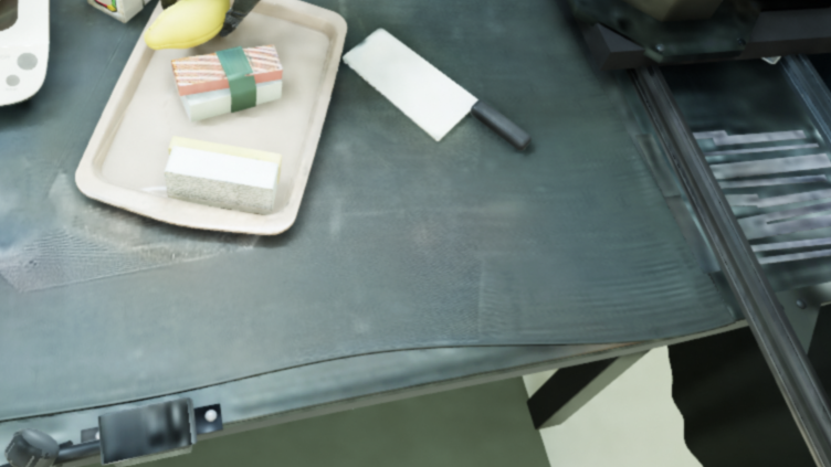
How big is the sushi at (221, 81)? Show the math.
Real size ~ 7.6 cm
Edges: (178, 91), (282, 67)
Apparent size = sqrt((282 - 178)**2 + (91 - 67)**2) = 107 px
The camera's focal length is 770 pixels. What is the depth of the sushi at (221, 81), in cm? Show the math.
Depth = focal length * real size / apparent size = 770 * 7.6 / 107 = 54.7 cm
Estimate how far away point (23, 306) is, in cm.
47.1
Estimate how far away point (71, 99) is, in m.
0.561
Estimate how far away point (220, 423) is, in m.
0.458
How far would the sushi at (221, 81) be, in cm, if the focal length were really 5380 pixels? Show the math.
Depth = focal length * real size / apparent size = 5380 * 7.6 / 107 = 382.1 cm
